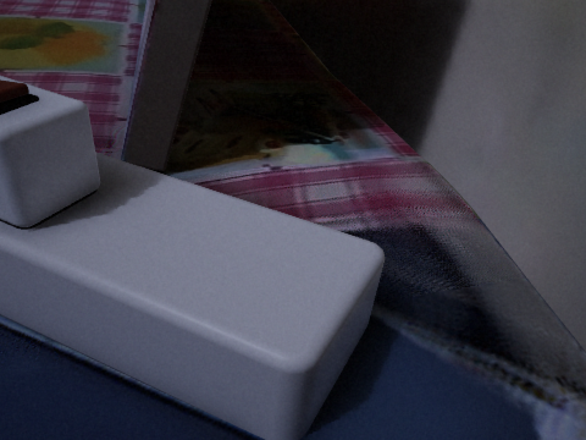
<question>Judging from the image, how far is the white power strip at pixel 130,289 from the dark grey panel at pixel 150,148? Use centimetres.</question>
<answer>approximately 10.6 centimeters</answer>
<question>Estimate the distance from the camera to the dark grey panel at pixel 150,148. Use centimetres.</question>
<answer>approximately 19.6 centimeters</answer>
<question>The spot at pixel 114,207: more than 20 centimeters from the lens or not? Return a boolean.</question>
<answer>false</answer>
